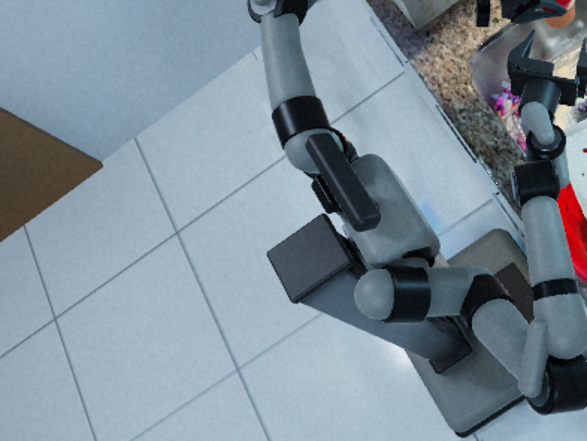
Report the depth value at the spot at pixel (2, 23).
Answer: 246 centimetres
The spot at pixel (117, 5) — depth?
Answer: 258 centimetres
Say which is more distant from the camera: the spot at pixel (344, 145) or the spot at pixel (533, 97).
Answer: the spot at pixel (344, 145)
How much more distant than the spot at pixel (402, 262) is the spot at pixel (23, 0)?
Answer: 131 centimetres
Estimate depth: the spot at pixel (366, 236).
Answer: 113 centimetres
Estimate how far the spot at pixel (366, 236) lies from the spot at pixel (402, 262) in the physical scene.
Answer: 7 centimetres
